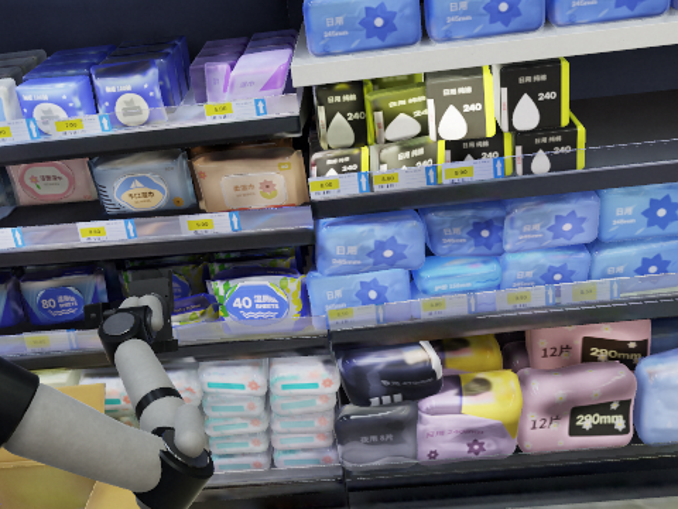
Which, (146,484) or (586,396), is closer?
(146,484)

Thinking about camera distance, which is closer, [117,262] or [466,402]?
[466,402]

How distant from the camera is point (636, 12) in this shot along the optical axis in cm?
131.6

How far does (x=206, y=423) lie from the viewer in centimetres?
159.6

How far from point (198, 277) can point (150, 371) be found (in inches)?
17.93

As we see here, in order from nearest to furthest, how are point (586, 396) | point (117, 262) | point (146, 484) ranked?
point (146, 484), point (586, 396), point (117, 262)

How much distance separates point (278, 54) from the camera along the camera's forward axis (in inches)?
54.43

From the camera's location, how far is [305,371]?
156.6 cm

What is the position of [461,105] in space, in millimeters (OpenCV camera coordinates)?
(188, -229, 1348)

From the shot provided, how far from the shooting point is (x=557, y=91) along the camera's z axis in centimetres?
135.3

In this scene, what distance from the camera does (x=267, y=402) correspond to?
1628 mm

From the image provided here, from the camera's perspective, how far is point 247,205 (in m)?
1.528

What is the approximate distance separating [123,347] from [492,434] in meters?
0.711

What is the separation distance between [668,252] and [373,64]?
59.9 centimetres

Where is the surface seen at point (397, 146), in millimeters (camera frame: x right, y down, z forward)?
(93, -172, 1396)

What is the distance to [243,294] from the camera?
153.2 cm
